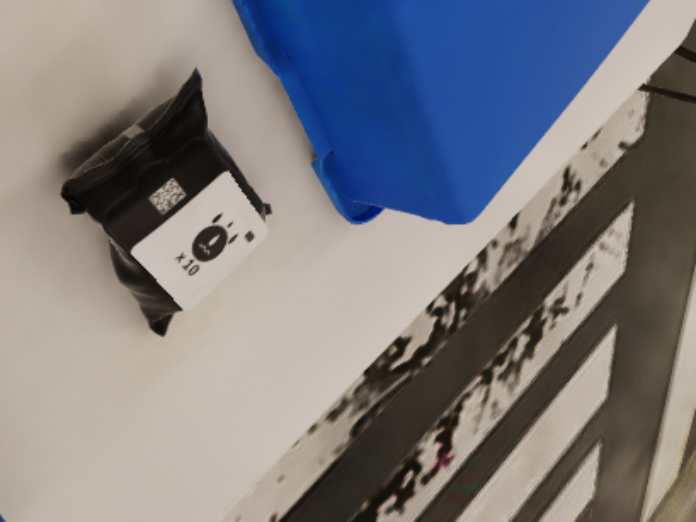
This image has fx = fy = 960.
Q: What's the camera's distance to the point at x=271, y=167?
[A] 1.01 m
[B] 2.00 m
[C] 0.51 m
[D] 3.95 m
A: C
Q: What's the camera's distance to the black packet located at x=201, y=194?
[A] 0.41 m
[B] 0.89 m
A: A
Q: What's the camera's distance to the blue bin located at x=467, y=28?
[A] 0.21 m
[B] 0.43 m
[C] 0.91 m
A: B
